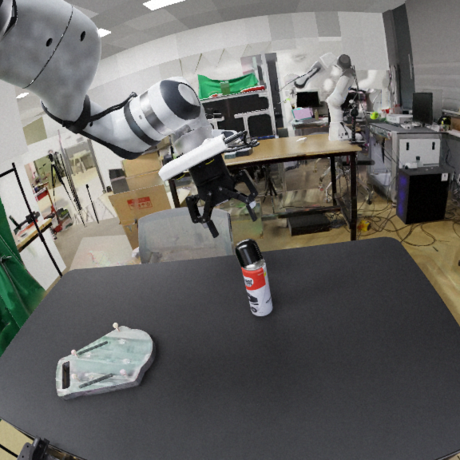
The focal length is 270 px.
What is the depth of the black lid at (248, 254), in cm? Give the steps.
Real size ≈ 5.1 cm
Opposite edges: (243, 240), (252, 263)
Size in pixels = √((252 − 243)² + (263 − 240)²) = 25 px
Distance = focal length × real size ÷ size in pixels = 270 × 5.1 ÷ 25 = 55.1 cm
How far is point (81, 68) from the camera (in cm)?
21.2
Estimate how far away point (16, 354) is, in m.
0.513
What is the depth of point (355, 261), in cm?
75.0
